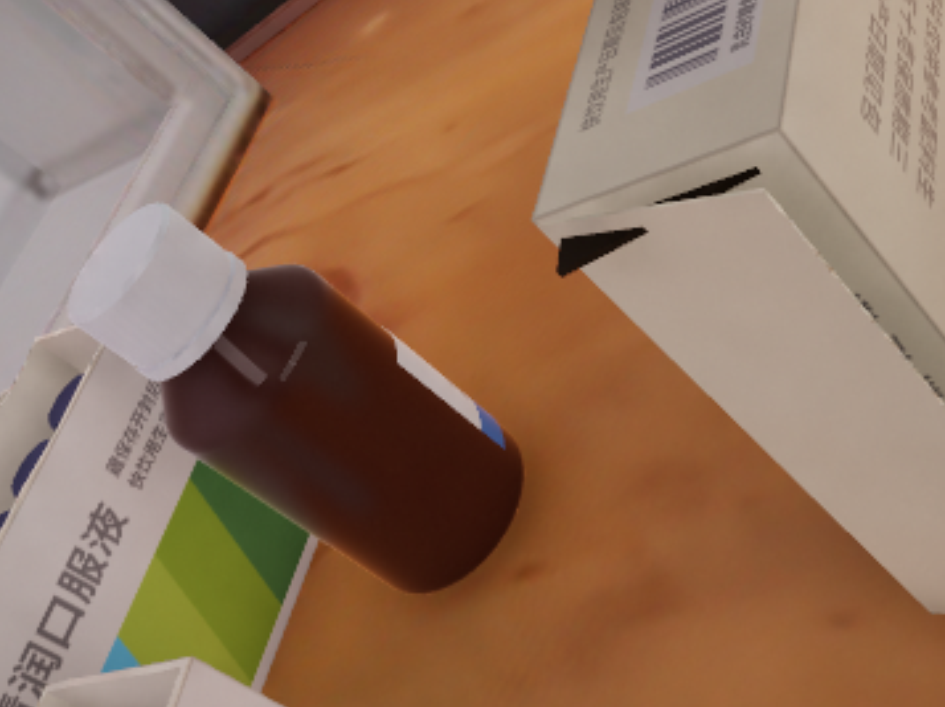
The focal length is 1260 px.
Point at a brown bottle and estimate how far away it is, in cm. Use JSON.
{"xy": [446, 483], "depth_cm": 25.4}
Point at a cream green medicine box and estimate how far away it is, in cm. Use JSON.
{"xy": [745, 99], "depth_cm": 12.6}
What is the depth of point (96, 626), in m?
0.265
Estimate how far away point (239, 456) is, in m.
0.236
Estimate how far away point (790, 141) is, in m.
0.121
